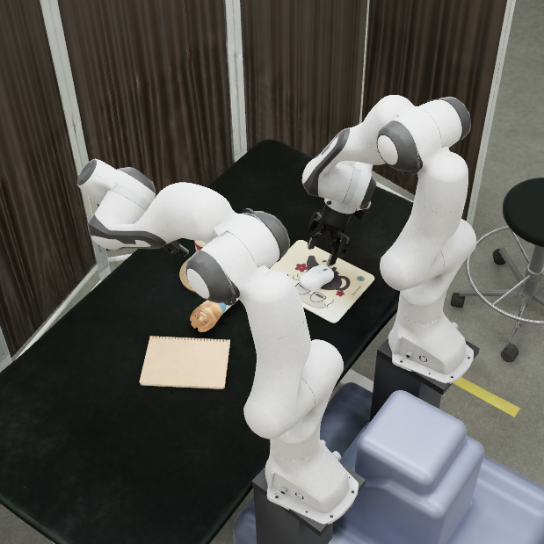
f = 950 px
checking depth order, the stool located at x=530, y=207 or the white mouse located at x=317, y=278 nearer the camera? white mouse
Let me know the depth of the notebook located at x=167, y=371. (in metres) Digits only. 2.44
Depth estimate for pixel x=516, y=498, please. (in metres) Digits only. 2.58
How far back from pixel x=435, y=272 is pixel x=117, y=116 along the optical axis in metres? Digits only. 0.92
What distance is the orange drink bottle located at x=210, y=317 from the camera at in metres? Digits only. 2.50
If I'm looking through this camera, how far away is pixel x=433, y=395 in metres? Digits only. 2.61
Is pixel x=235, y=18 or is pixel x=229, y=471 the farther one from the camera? pixel x=235, y=18
